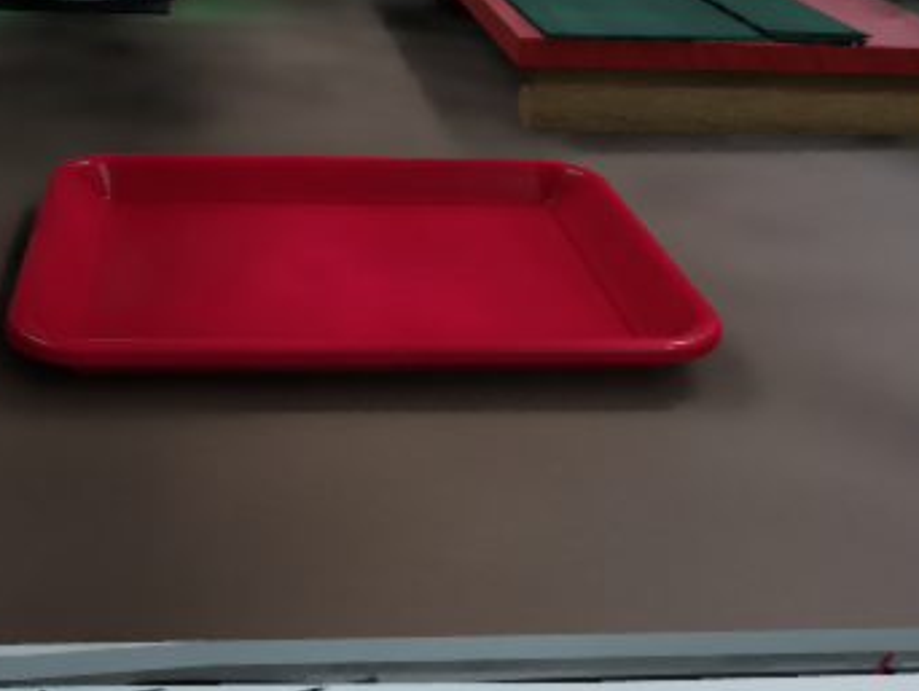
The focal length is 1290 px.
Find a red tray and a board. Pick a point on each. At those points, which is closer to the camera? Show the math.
Red tray: at (514, 297), depth: about 68.6 cm
Board: at (896, 68), depth: about 95.5 cm
Depths: 68.6 < 95.5
Answer: red tray
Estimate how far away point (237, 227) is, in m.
0.757
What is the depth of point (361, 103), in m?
1.011
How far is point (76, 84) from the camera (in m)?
1.018
